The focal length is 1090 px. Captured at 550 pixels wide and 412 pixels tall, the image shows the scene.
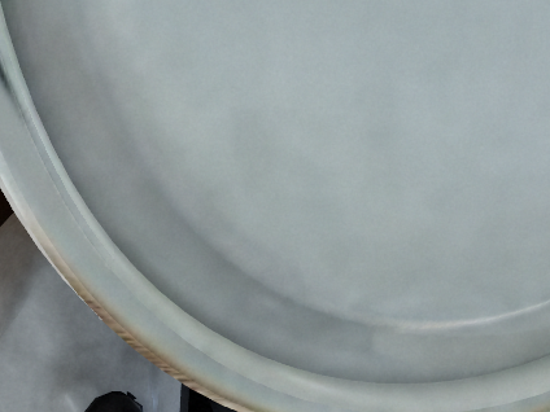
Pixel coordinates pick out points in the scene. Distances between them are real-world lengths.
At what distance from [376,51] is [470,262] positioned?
0.069 m

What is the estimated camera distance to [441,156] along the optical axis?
0.290m

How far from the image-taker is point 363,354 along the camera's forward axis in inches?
11.71

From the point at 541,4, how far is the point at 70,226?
0.141 m

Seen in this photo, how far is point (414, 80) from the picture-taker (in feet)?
0.917

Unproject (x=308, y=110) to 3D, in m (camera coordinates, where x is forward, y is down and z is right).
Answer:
(0.266, -0.023, 0.008)

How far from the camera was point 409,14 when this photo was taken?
0.274 metres

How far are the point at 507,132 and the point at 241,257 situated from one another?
3.30 inches

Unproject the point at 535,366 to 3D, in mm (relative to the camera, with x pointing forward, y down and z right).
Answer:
(327, 48, 78)

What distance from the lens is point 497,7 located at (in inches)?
11.28

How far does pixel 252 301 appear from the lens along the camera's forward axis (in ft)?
0.904

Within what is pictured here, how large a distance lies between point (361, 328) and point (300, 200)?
0.045 metres

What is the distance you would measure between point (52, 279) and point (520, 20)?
1.710ft

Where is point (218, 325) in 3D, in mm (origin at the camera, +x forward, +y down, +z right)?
(272, 30, -14)

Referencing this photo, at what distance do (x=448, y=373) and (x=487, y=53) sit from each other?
9.2cm

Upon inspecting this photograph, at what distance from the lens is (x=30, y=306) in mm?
751

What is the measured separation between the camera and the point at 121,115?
244 millimetres

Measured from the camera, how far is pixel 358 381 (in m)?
0.299
